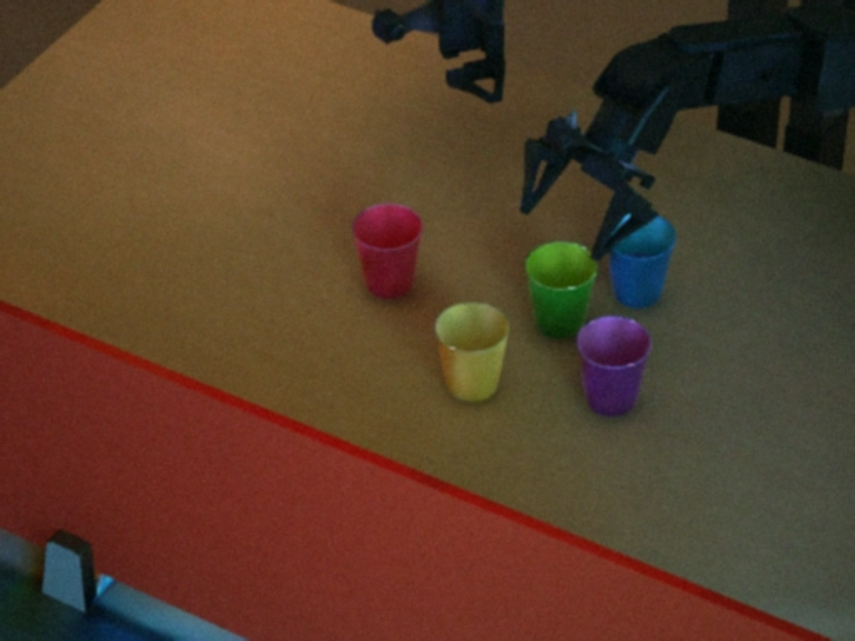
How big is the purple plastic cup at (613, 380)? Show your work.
Real size: about 10.3 cm
Edge pixels: (613, 317), (613, 416)
Size in pixels = 416 - 317 = 99 px
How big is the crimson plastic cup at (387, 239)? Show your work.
Real size: about 10.3 cm
Edge pixels: (387, 203), (387, 298)
Size in pixels = 298 - 203 = 95 px
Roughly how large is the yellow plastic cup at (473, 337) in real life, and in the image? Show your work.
Real size: about 10.2 cm
Edge pixels: (466, 302), (487, 397)
Size in pixels = sqrt((487 - 466)^2 + (397 - 302)^2) = 97 px
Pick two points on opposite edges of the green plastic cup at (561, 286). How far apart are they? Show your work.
Real size: about 10.3 cm
Edge pixels: (561, 242), (561, 338)
Size in pixels = 338 - 242 = 96 px
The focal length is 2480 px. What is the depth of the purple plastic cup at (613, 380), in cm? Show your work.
Distance = focal length * real size / size in pixels = 2480 * 10.3 / 99 = 258.0 cm
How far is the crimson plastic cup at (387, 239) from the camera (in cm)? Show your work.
Distance = focal length * real size / size in pixels = 2480 * 10.3 / 95 = 268.9 cm
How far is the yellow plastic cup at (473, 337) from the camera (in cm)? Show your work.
Distance = focal length * real size / size in pixels = 2480 * 10.2 / 97 = 260.8 cm
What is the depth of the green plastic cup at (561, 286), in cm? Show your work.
Distance = focal length * real size / size in pixels = 2480 * 10.3 / 96 = 266.1 cm
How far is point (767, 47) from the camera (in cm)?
257.0
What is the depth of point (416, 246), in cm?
265.5
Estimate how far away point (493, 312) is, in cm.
256.5
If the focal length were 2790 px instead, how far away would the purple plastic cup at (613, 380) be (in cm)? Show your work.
Distance = focal length * real size / size in pixels = 2790 * 10.3 / 99 = 290.3 cm
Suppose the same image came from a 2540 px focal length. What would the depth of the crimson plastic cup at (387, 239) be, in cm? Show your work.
Distance = focal length * real size / size in pixels = 2540 * 10.3 / 95 = 275.4 cm
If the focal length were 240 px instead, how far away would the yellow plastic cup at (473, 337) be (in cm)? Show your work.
Distance = focal length * real size / size in pixels = 240 * 10.2 / 97 = 25.2 cm
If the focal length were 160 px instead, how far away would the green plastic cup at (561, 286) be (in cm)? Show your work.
Distance = focal length * real size / size in pixels = 160 * 10.3 / 96 = 17.2 cm
